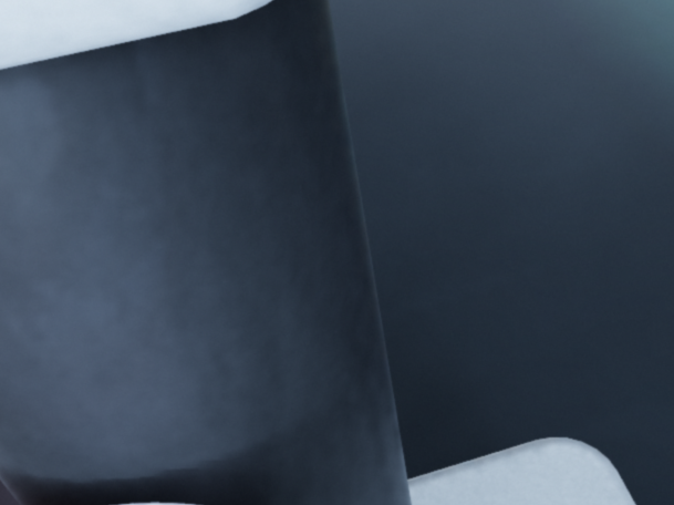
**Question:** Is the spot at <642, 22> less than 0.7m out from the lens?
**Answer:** Nope.

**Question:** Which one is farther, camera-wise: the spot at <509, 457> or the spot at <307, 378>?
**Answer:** The spot at <509, 457> is further.

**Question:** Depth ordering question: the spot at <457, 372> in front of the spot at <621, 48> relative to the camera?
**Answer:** Yep.

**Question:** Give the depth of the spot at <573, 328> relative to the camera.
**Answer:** About 1.24m.

